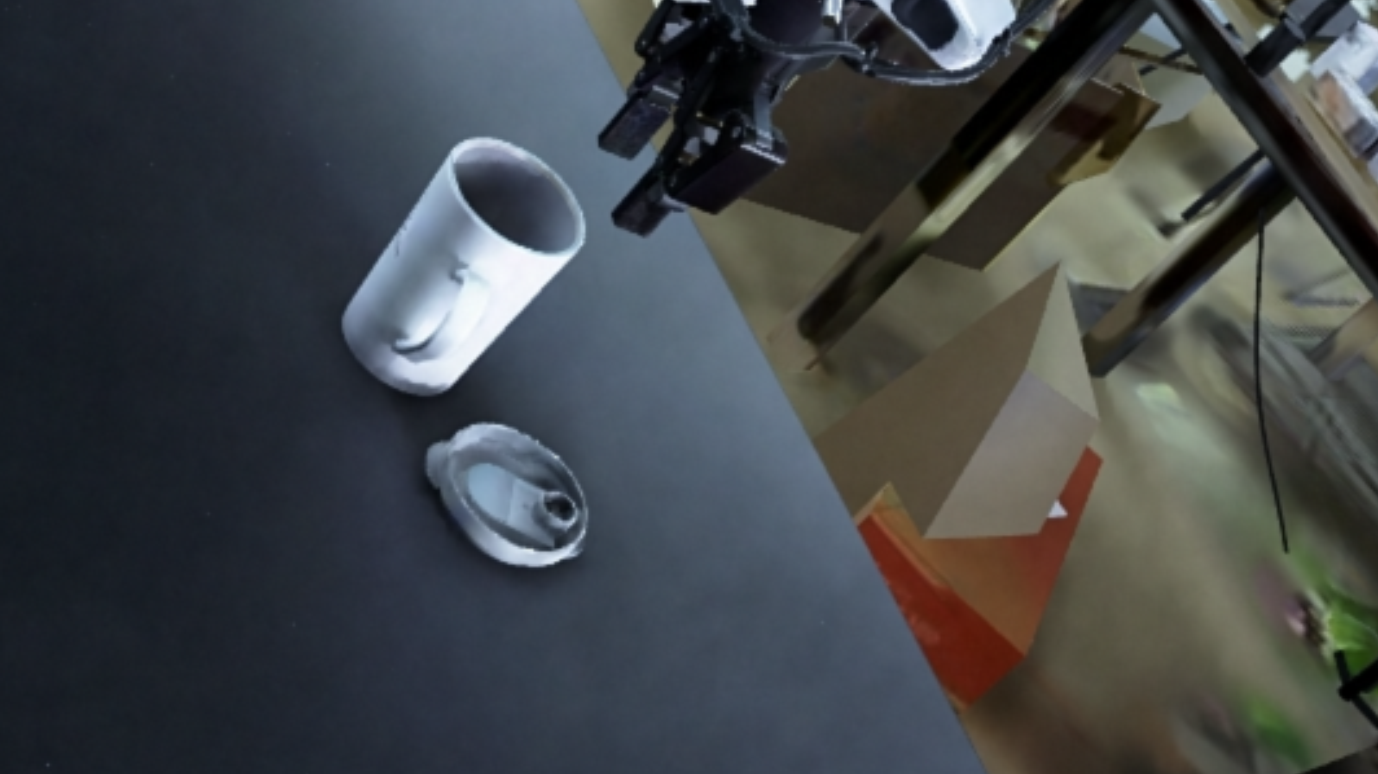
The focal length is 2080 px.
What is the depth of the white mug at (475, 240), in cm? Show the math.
Physical size ≈ 14.6 cm
Edges: (362, 362), (547, 165)
Apparent size = √((547 - 362)² + (362 - 165)²) = 270 px
Depth = focal length · physical size / apparent size = 2080 · 14.6 / 270 = 112.5 cm
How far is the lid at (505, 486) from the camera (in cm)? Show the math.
Physical size ≈ 8.9 cm
Edges: (472, 424), (547, 563)
Apparent size = √((547 - 472)² + (563 - 424)²) = 158 px
Depth = focal length · physical size / apparent size = 2080 · 8.9 / 158 = 117.2 cm
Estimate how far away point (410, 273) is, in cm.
109.7
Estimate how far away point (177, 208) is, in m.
1.12
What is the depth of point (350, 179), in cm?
124.0
